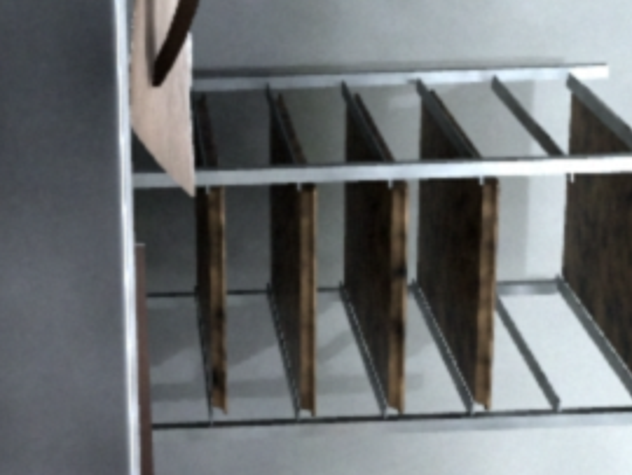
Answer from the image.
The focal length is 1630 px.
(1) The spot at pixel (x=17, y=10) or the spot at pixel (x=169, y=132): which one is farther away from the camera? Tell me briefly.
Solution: My answer is the spot at pixel (x=169, y=132).
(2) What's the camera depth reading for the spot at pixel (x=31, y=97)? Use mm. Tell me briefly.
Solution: Its depth is about 209 mm.
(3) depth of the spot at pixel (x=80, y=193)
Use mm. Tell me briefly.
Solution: It's about 212 mm away.
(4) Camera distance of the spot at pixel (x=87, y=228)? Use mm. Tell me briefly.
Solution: The spot at pixel (x=87, y=228) sits about 213 mm away.
